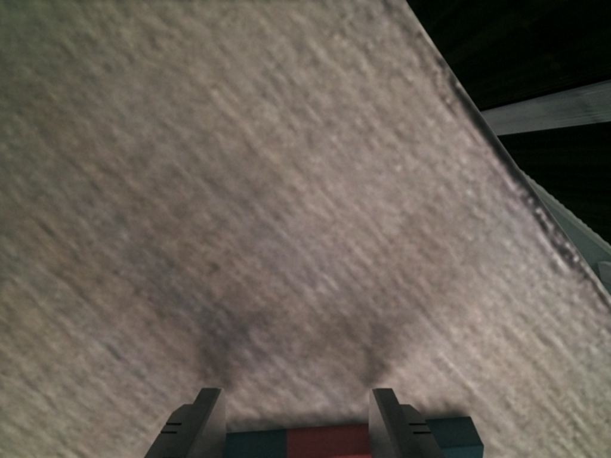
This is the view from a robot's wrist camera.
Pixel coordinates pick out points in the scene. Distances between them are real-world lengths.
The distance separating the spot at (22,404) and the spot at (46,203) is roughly 0.08 m.
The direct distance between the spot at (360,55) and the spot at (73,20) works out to 0.09 m.
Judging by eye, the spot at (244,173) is 0.13 m from the camera.
